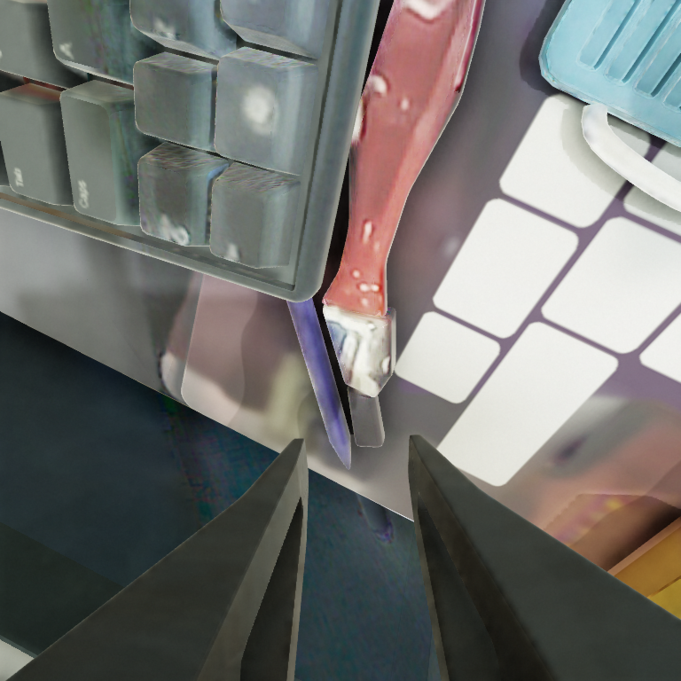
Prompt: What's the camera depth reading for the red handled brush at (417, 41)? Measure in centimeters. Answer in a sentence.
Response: From the lens, the red handled brush at (417, 41) is about 9.4 centimetres away.

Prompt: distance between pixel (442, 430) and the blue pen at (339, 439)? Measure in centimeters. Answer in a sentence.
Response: The distance from pixel (442, 430) to the blue pen at (339, 439) is 3.8 centimetres.

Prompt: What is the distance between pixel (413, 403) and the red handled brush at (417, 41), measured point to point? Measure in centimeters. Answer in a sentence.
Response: Between pixel (413, 403) and the red handled brush at (417, 41), the distance is 10.8 centimetres.

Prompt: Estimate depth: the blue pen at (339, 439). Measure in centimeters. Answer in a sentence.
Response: The distance from the camera to the blue pen at (339, 439) is 16.1 centimetres.

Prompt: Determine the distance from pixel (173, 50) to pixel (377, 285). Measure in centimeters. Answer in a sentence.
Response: The vector from pixel (173, 50) to pixel (377, 285) has a length of 7.5 centimetres.

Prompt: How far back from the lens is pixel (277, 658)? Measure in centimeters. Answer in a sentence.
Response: Pixel (277, 658) appears at a camera distance of 8.2 centimetres.

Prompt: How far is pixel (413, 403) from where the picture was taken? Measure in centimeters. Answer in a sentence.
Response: From where the picture was taken, pixel (413, 403) is about 15.4 centimetres away.

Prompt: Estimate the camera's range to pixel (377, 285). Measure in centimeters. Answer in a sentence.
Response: The camera depth at pixel (377, 285) is 12.4 centimetres.

